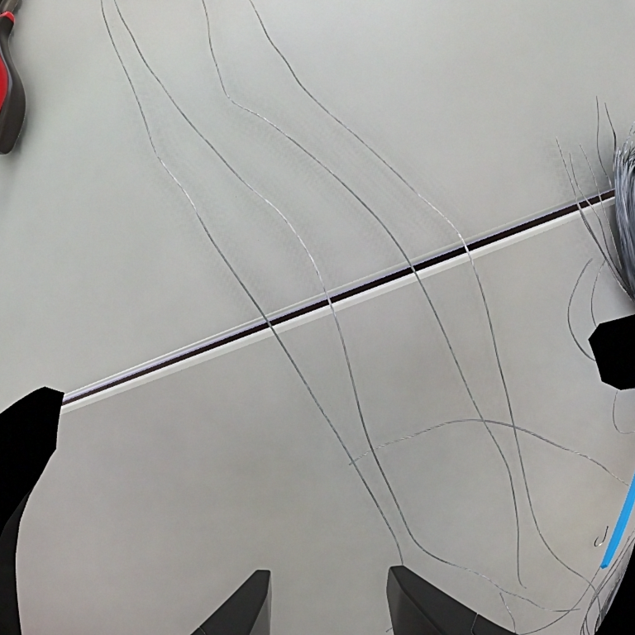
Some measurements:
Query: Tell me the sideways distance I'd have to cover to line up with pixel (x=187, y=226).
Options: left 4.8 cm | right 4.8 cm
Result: left 4.8 cm
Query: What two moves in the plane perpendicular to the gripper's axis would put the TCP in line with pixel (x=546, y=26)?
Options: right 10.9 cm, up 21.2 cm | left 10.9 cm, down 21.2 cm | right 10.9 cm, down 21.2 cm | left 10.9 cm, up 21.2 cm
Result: right 10.9 cm, up 21.2 cm
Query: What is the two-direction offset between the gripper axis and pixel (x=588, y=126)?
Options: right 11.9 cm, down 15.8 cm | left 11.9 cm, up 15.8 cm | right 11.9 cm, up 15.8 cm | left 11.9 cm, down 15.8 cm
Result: right 11.9 cm, up 15.8 cm
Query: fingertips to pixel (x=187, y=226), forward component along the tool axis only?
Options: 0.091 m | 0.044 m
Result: 0.044 m
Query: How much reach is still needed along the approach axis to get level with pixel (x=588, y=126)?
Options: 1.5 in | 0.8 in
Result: 1.5 in
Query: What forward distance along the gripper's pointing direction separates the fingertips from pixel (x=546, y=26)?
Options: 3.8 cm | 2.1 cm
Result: 3.8 cm
